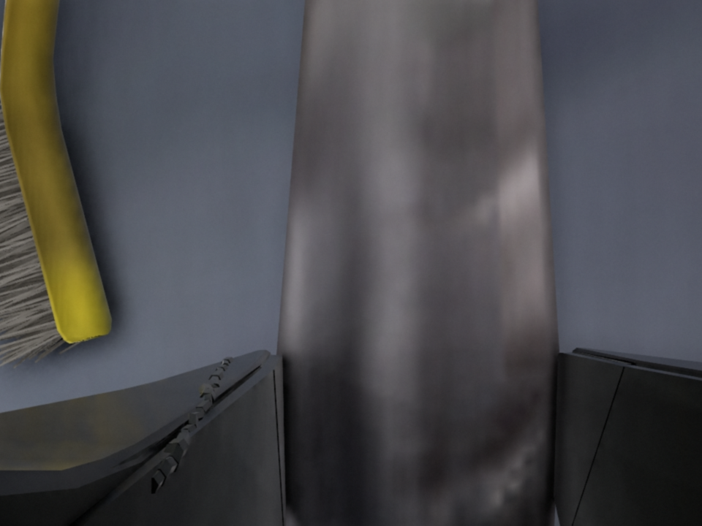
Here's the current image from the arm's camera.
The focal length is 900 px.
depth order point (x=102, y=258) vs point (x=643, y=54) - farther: point (x=102, y=258)
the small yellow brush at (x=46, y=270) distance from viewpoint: 0.15 m
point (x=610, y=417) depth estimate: 0.07 m
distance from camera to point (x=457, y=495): 0.08 m
